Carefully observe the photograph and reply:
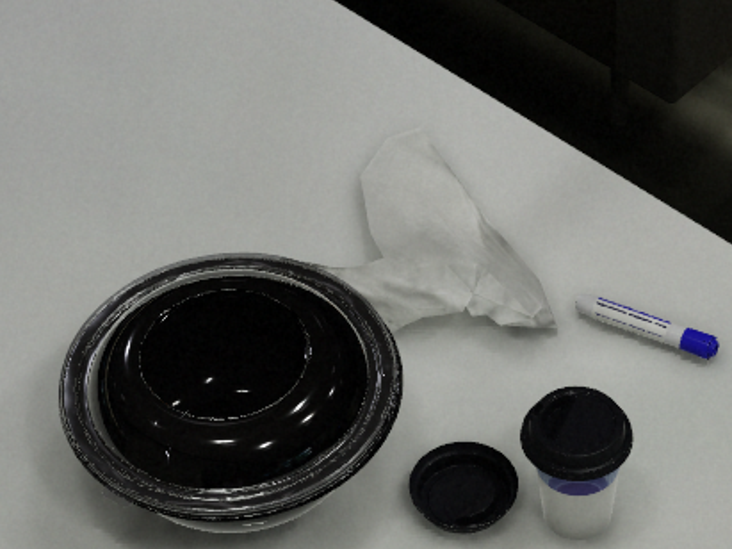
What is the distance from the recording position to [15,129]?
2478mm

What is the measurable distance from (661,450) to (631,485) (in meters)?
0.042

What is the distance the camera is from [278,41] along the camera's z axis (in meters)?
2.537

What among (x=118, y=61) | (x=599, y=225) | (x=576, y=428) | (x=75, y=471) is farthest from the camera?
(x=118, y=61)

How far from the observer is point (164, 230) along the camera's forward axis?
2.386m

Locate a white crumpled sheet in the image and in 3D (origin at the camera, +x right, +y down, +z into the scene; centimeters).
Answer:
[439, 229], at (5.9, -3.7, 232.2)

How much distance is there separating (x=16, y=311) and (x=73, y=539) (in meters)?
0.243

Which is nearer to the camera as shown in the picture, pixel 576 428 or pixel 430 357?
pixel 576 428

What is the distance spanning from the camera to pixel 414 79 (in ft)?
8.189

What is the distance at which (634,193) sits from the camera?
2.390 m

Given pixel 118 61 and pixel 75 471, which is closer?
pixel 75 471

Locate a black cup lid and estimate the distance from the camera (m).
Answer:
[447,498], 2.178 m

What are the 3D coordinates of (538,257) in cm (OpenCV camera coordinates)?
(14.1, -1.4, 234.5)

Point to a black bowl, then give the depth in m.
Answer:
[243, 524], 2.085 m

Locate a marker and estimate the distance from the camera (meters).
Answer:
[606, 311], 2.280 meters

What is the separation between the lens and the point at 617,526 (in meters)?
2.155

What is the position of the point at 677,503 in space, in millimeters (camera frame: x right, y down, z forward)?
(235, 173, 2167)

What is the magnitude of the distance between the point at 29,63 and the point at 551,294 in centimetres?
53.5

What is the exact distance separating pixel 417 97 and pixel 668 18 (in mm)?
758

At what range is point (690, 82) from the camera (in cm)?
326.3

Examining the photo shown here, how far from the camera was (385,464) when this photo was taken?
2.206 meters
